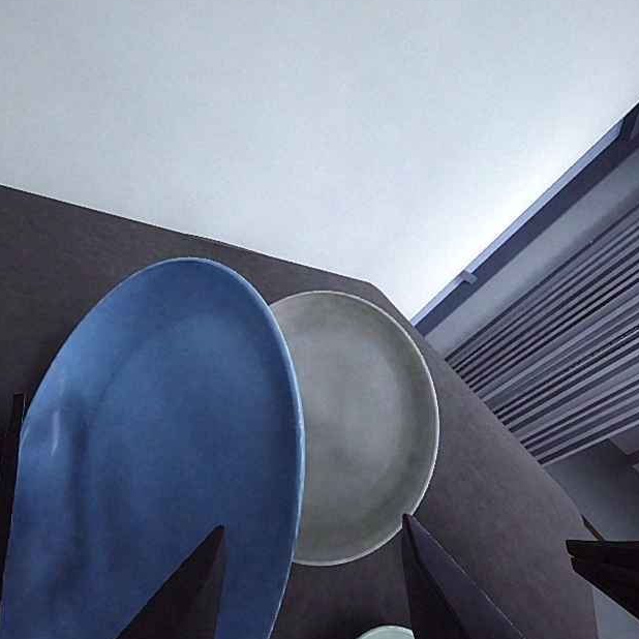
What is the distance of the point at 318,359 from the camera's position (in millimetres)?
246

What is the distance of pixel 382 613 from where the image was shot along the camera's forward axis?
0.781 feet

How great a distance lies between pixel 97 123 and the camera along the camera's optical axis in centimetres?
32.2

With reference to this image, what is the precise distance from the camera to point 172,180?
0.410m

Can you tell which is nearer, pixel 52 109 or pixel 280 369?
pixel 280 369

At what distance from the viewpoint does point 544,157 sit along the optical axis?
96.3cm

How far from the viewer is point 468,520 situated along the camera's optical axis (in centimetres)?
38.8

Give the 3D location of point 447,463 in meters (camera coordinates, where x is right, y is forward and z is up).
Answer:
(0.209, 0.455, -0.235)

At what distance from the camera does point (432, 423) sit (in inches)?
7.10

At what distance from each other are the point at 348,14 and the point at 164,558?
0.606m

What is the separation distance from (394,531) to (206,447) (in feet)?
0.405

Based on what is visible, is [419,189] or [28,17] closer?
[28,17]

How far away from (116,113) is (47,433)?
1.231 feet

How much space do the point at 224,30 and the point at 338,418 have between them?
0.467m

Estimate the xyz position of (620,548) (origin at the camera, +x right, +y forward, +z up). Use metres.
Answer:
(0.250, 0.236, -0.190)

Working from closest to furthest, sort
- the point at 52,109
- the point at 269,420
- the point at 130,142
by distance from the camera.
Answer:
1. the point at 269,420
2. the point at 52,109
3. the point at 130,142

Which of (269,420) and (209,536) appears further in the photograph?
(269,420)

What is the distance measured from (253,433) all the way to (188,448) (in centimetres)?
4.0

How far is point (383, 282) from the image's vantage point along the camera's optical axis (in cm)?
103.9

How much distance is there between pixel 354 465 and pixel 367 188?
610 mm

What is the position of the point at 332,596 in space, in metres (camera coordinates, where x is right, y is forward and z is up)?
(0.010, 0.225, -0.225)

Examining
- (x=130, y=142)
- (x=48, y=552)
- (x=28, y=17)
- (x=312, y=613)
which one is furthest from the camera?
(x=130, y=142)

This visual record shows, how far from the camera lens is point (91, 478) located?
156 mm
